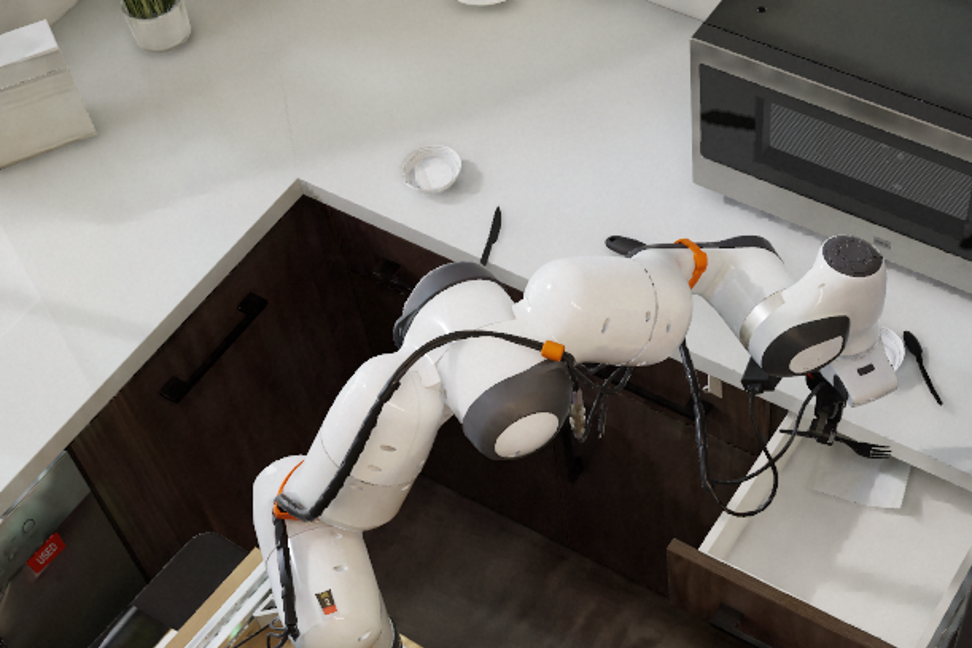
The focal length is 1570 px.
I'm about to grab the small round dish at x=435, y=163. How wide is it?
0.09 m
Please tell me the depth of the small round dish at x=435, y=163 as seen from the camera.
2.41 m
